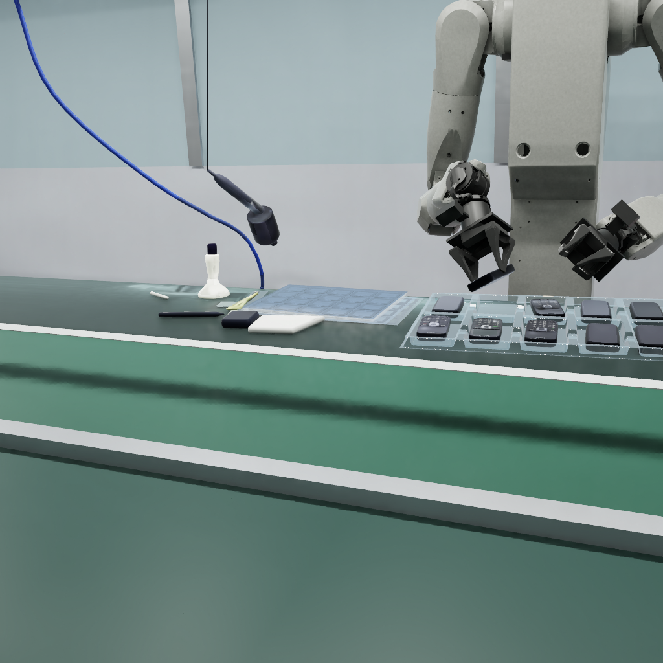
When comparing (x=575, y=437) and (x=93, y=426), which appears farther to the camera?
(x=93, y=426)

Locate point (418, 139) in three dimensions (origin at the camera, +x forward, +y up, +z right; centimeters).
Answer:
(264.3, 68.1, 30.9)

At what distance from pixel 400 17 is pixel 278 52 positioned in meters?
0.469

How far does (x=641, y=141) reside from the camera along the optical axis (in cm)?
239.8

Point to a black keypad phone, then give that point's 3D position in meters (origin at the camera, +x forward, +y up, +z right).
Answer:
(476, 325), at (1.323, 0.011, 0.258)

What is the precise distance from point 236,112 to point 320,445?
2197 millimetres

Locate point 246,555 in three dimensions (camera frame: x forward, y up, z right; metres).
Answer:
(0.694, -0.208, -0.079)

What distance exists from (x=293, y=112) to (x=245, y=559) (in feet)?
7.634

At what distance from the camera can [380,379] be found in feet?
3.723

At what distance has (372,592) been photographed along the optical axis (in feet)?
2.079

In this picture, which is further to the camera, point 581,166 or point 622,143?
point 622,143

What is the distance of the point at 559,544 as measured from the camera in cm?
69.1

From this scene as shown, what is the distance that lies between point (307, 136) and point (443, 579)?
234.1 centimetres

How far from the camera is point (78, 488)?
0.832m

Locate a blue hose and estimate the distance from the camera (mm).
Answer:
(33,54), 1339 mm

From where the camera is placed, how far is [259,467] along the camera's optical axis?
0.821 meters

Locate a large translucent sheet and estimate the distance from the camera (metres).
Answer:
(319, 305), 1.506 metres

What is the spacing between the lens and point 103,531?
0.744 metres

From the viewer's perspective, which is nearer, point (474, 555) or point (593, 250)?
point (474, 555)

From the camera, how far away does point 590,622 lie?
587 mm
